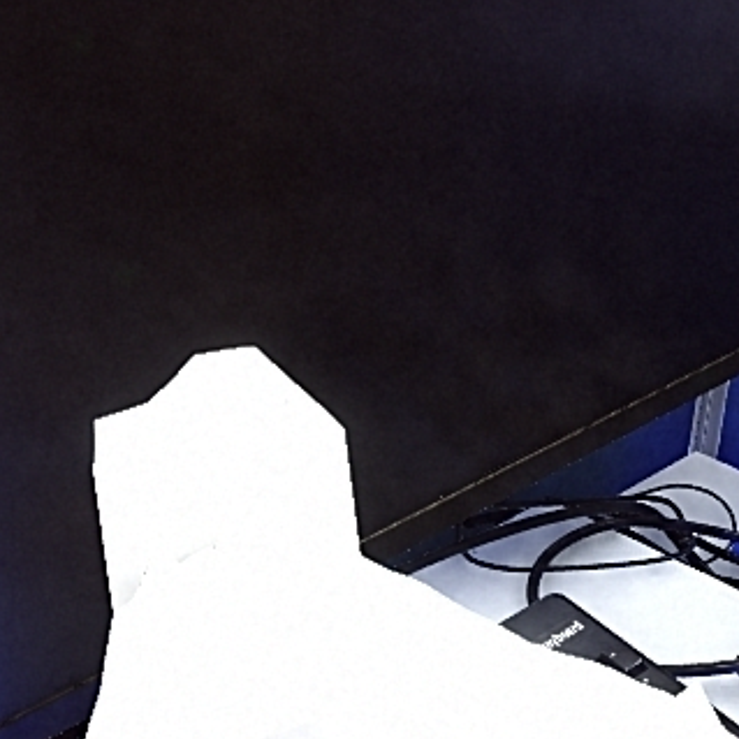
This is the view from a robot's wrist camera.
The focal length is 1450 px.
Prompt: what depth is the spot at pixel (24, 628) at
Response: The estimated depth of the spot at pixel (24, 628) from the camera is 41.7 centimeters.

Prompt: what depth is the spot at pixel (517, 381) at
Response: The estimated depth of the spot at pixel (517, 381) from the camera is 54.7 centimeters.

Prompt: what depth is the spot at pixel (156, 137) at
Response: The estimated depth of the spot at pixel (156, 137) from the camera is 38.8 centimeters.

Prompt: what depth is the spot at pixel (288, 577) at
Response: The estimated depth of the spot at pixel (288, 577) from the camera is 9.2 centimeters.

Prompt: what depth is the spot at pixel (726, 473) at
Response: The estimated depth of the spot at pixel (726, 473) from the camera is 97.6 centimeters.

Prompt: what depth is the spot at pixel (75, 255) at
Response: The estimated depth of the spot at pixel (75, 255) from the camera is 38.3 centimeters.

